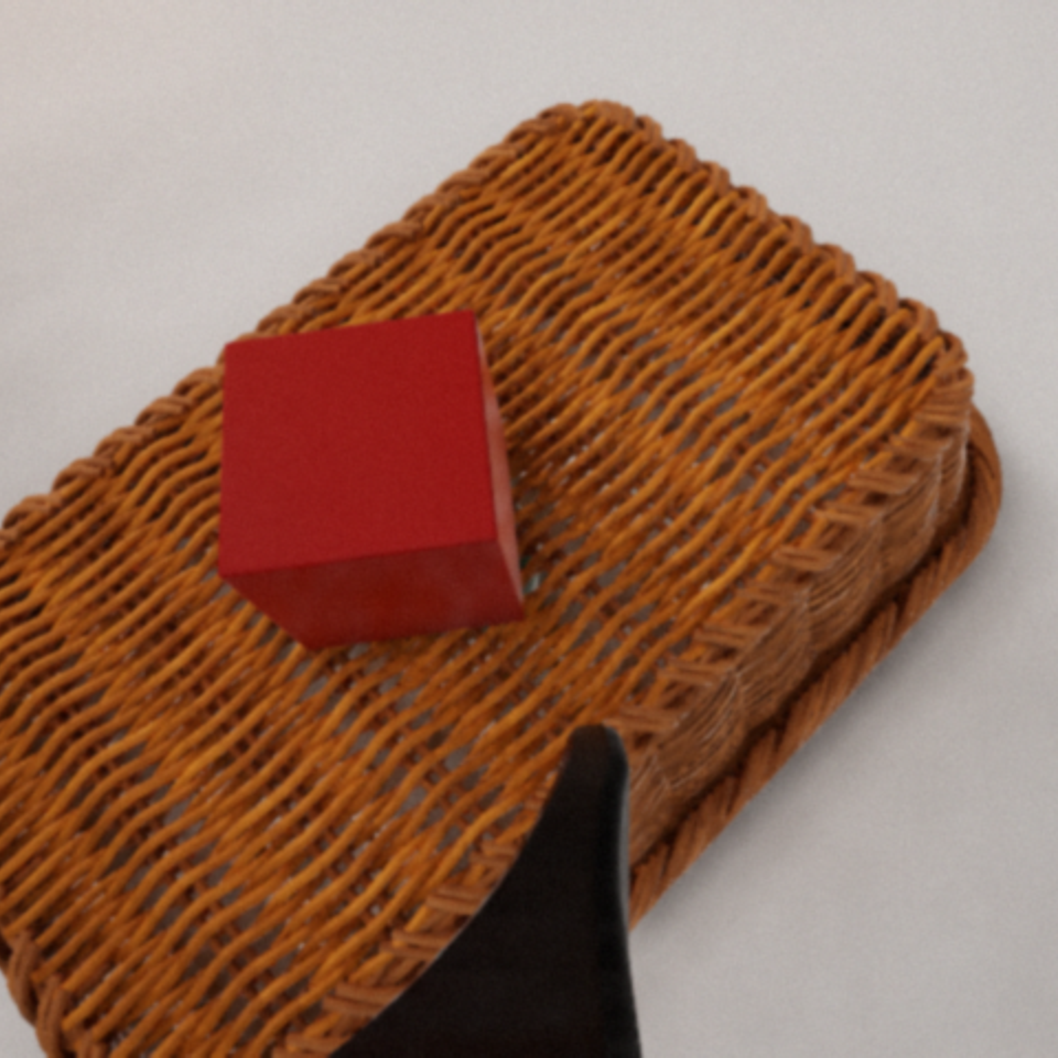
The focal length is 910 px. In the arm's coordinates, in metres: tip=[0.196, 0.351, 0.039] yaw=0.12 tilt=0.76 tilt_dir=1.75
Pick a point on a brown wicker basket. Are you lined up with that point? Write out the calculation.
Brown wicker basket: at (686, 761)
Spot straight below the gripper: (786, 848)
Gap right in the image ≈ -0.026 m
Gap up in the image ≈ 0.017 m
Image right, in the arm's axes = (cos(yaw), sin(yaw)) = (cos(0.12), sin(0.12)) = (0.993, 0.120)
Image up, in the arm's axes = (-sin(yaw), cos(yaw)) = (-0.120, 0.993)
Move = gap right × image right + gap up × image up = -0.026 × (0.993, 0.120) + 0.017 × (-0.120, 0.993) = (-0.028, 0.014) m
Target = tip + move = (0.196, 0.351) + (-0.028, 0.014) = (0.168, 0.365) m
Distance to move = √((-0.028)² + 0.014²) = 0.031 m
Lined up (within 0.02 m)? 0.031 ≥ 0.02, so no
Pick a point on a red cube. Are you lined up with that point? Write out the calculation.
Red cube: at (336, 424)
Spot straight below the gripper: (786, 848)
Gap right in the image ≈ -0.089 m
Gap up in the image ≈ 0.065 m
Image right, in the arm's axes = (cos(yaw), sin(yaw)) = (cos(0.12), sin(0.12)) = (0.993, 0.120)
Image up, in the arm's axes = (-sin(yaw), cos(yaw)) = (-0.120, 0.993)
Move = gap right × image right + gap up × image up = -0.089 × (0.993, 0.120) + 0.065 × (-0.120, 0.993) = (-0.096, 0.054) m
Target = tip + move = (0.196, 0.351) + (-0.096, 0.054) = (0.100, 0.405) m
Distance to move = √((-0.096)² + 0.054²) = 0.110 m
Lined up (within 0.02 m)? 0.110 ≥ 0.02, so no
